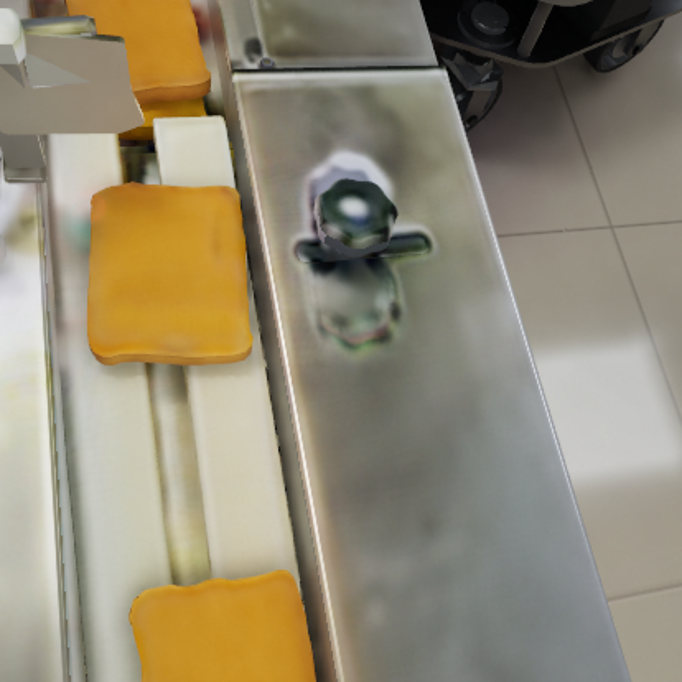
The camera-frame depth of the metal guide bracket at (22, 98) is thirty-seven centimetres.
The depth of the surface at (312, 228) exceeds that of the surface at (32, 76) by six centimetres.
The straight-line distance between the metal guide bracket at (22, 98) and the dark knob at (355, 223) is fifteen centimetres.
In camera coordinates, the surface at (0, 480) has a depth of thirty-four centimetres.
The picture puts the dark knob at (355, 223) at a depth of thirty-eight centimetres.
